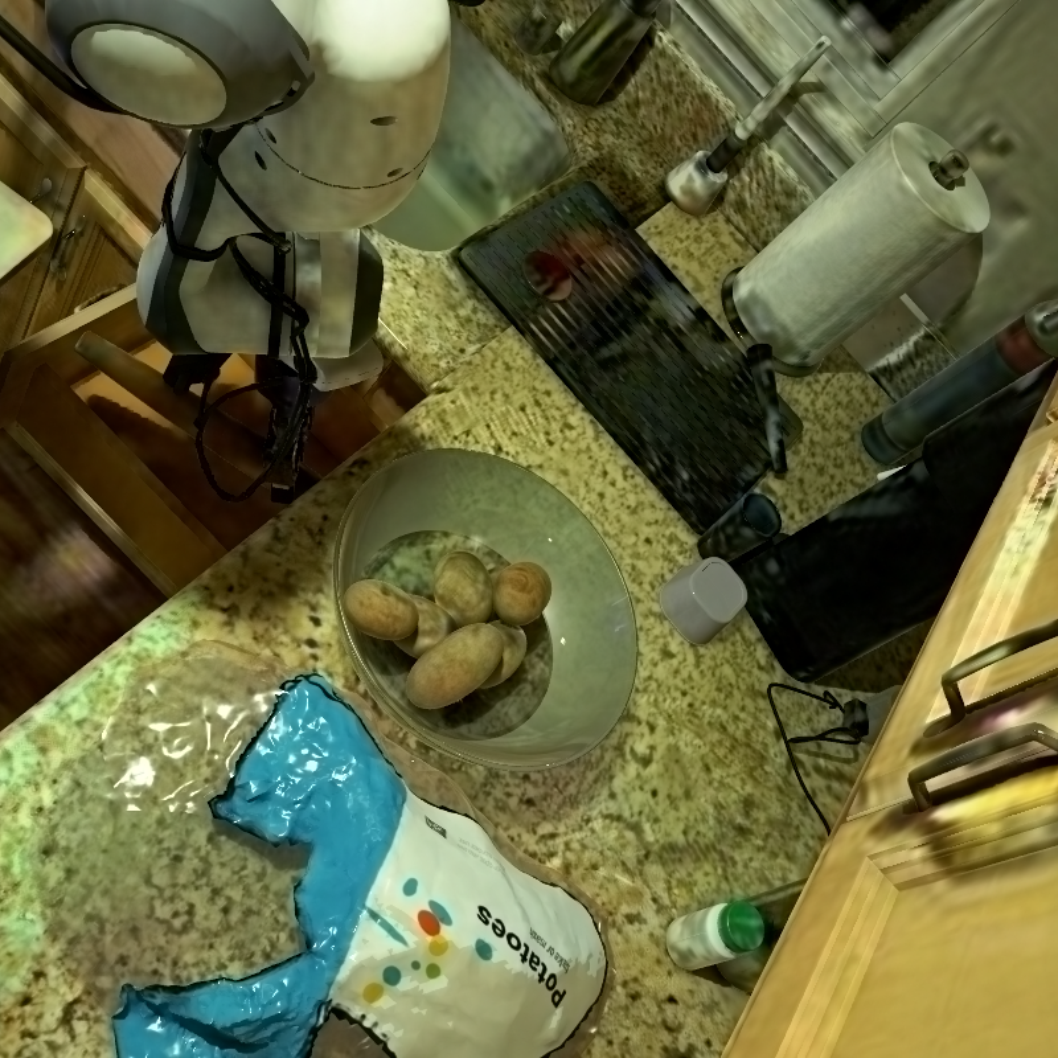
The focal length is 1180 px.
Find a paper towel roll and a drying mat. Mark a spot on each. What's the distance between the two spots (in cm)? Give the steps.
Paper towel roll: pixel (880, 195), depth: about 134.6 cm
Drying mat: pixel (701, 378), depth: about 143.3 cm
Gap across the image: about 27.6 cm
Depth gap = 143.3 - 134.6 = 8.7 cm
Total distance = sqrt(gap across the image^2 + depth gap^2) = sqrt(27.6^2 + 8.7^2) = 28.9 cm
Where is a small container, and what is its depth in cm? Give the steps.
Location: (718, 590)
Edge pixels: (673, 626), (731, 568)
Apparent span = sqrt((731 - 673)^2 + (626 - 568)^2) = 82 px
True span: about 9.1 cm
Distance = focal length * true span / apparent span = 1180 * 9.1 / 82 = 131.0 cm
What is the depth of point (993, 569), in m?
0.63
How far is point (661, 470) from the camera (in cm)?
132.2
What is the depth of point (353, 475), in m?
1.11
